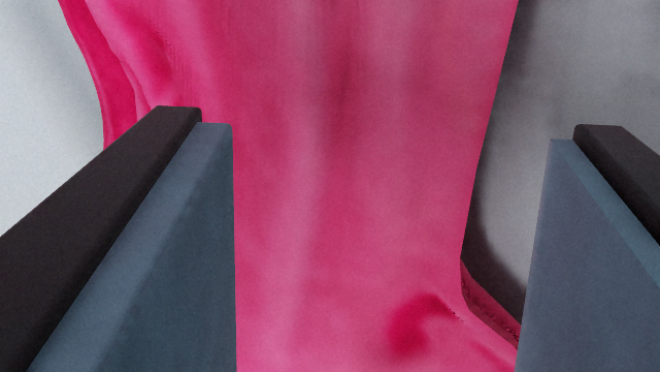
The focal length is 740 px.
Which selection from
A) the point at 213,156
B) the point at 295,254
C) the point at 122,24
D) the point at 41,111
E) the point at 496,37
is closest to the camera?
the point at 213,156

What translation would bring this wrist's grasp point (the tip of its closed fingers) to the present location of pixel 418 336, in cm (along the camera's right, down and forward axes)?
(1.2, 2.0, 6.9)

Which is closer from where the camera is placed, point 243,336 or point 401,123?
point 401,123

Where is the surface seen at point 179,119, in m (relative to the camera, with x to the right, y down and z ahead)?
(-0.013, -0.006, 0.063)

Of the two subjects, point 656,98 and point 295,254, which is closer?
point 656,98

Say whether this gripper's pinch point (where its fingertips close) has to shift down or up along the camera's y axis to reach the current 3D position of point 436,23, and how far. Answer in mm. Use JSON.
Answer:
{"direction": "up", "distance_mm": 30}

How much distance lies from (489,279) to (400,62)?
65 millimetres

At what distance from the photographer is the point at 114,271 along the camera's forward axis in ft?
0.13

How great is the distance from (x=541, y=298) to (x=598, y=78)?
0.176 feet

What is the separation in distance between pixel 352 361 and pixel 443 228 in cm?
3.8

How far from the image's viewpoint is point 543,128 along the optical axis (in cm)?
12.0

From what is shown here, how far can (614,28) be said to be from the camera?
0.333 feet

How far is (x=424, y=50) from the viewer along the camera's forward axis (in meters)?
0.10

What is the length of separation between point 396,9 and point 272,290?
61mm

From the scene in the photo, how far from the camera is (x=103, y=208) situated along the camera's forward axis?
4.6cm

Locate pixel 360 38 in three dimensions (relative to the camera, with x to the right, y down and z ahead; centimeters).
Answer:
(0.4, -2.1, 10.6)

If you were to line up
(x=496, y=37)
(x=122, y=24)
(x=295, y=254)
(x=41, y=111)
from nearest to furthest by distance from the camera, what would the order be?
(x=496, y=37)
(x=295, y=254)
(x=122, y=24)
(x=41, y=111)

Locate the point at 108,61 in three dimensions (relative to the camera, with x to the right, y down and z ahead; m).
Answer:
(-0.059, -0.033, 0.197)

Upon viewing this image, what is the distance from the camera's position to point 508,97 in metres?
0.12

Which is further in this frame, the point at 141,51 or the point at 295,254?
the point at 141,51

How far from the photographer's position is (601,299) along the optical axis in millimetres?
50

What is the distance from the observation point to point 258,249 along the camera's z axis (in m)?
0.14

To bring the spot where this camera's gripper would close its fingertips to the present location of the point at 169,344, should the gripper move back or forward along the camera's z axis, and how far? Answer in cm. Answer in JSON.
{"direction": "back", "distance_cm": 2.6}

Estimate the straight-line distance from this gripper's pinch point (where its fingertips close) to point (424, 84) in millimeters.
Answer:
44

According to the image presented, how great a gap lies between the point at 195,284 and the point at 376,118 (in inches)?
2.50

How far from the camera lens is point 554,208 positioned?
2.47 inches

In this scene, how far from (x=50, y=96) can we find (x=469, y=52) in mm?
222
